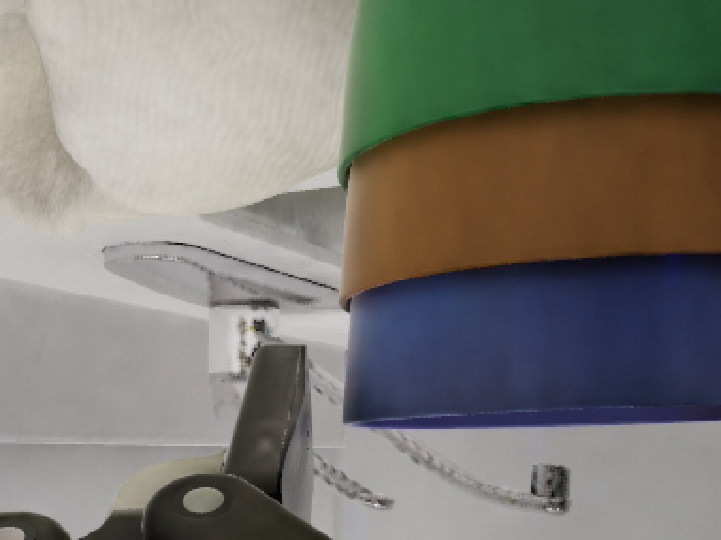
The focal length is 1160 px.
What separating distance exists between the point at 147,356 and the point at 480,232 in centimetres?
77.1

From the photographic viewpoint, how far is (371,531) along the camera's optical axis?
118.9 cm

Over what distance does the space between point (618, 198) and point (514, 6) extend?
0.026 m

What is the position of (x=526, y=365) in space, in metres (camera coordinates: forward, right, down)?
(0.127, 0.018, 0.011)

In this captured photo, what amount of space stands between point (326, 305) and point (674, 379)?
2.162 ft

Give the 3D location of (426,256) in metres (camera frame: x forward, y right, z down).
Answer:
(0.136, 0.008, -0.002)

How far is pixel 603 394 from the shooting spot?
123 mm

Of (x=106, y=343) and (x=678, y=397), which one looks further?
(x=106, y=343)

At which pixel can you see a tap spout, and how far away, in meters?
[544,492], 0.628 meters

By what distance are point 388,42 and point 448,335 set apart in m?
0.039

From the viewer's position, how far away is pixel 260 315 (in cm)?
71.4

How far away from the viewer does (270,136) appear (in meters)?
0.253

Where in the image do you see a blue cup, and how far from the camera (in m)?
[637, 315], 0.125 m

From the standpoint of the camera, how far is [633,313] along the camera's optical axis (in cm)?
12.5

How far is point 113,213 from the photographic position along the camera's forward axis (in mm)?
273

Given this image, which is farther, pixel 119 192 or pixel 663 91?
pixel 119 192

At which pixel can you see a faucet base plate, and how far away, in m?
(187,277), 0.652 m

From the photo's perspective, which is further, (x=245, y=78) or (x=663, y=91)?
(x=245, y=78)

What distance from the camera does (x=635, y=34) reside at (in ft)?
0.422

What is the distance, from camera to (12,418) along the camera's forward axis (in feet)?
2.424
